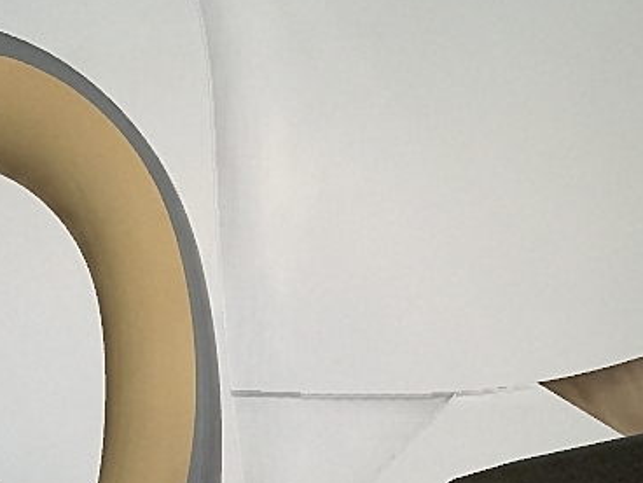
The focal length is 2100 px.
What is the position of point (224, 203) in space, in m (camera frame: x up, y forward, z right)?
(0.006, 0.349, -0.016)

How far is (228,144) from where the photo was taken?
1.160ft

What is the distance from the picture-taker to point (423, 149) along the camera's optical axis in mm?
354

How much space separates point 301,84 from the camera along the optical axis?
0.359 metres

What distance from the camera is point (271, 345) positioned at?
33.8 cm

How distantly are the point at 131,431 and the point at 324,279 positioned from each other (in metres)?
0.230

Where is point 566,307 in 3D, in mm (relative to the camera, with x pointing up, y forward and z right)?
(-11, 343, 40)

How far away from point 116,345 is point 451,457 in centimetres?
21.9

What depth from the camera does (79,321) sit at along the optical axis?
0.318 m

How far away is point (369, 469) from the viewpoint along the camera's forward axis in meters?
0.333

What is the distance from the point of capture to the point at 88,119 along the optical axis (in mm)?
123

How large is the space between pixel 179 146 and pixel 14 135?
21.6 cm

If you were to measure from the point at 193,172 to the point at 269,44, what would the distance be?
1.38 inches

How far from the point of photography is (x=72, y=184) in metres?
0.123

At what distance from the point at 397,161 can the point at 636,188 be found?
0.040 meters

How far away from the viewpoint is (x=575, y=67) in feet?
1.193

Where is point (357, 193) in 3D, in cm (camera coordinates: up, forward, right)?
(0.8, 35.0, 0.6)
